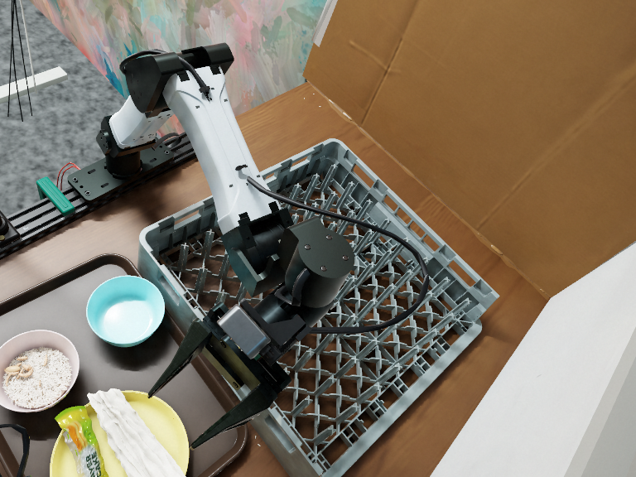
From the viewpoint of this photo, point (194,197) is 98 cm away.
Along the viewing axis, the grey dishwasher rack at (378,214) lies beyond the white napkin at (150,458) by 38 cm.
Looking through the camera, the blue bowl at (118,300) is about 80 cm away.
Along the camera's viewing axis, the pale pink bowl at (31,337) is 70 cm out.
